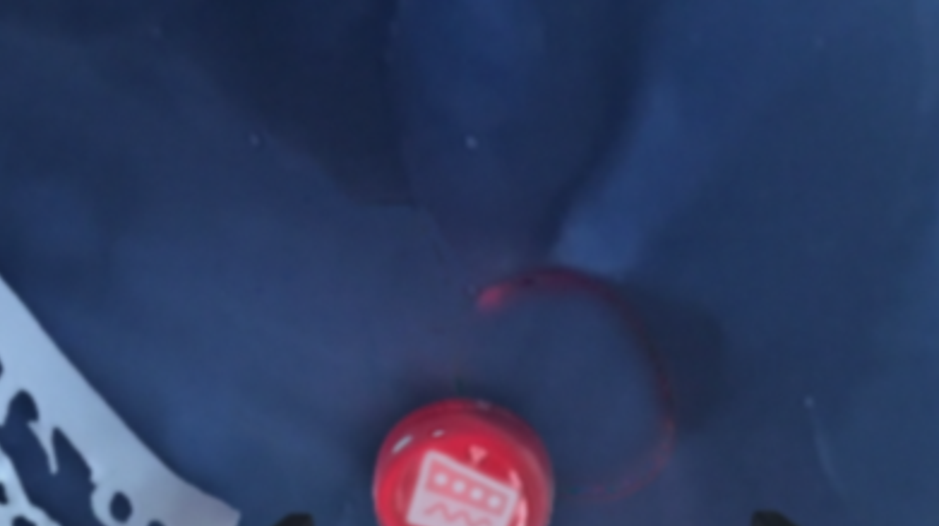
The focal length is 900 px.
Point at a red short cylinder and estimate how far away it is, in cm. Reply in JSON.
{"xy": [443, 503], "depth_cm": 17.4}
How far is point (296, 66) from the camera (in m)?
0.156
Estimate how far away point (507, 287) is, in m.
0.172
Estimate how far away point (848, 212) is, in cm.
16.6
